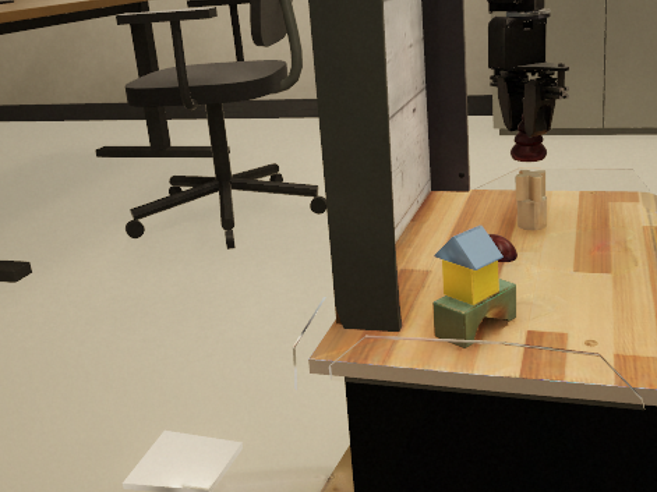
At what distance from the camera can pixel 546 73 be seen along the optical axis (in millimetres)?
666

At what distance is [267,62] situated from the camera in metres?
2.52

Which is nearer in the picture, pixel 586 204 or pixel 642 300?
pixel 642 300

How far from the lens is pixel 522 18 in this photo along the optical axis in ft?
2.14

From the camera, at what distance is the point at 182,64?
81.79 inches

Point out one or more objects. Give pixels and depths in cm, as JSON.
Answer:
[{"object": "yellow block", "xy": [459, 279], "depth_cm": 53.6}, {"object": "blue triangular roof block", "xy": [470, 243], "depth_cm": 52.8}, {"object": "dark red cone", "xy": [530, 154], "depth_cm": 69.9}, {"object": "green arch block", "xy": [447, 321], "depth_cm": 54.1}]

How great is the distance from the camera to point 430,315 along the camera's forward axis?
1.933ft

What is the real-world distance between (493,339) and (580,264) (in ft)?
0.51

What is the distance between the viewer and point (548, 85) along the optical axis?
660 millimetres

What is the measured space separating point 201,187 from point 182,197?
0.234 feet

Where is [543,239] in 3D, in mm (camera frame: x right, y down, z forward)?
(203, -7, 711)

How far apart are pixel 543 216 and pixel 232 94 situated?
1.57 meters

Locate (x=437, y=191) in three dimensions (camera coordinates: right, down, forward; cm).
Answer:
(12.6, -6.4, 87.4)

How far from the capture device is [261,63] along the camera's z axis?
2.50 meters

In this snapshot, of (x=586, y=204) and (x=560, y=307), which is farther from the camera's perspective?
(x=586, y=204)

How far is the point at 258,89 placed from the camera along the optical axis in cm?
219.7

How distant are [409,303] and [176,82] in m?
1.79

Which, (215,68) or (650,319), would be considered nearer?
(650,319)
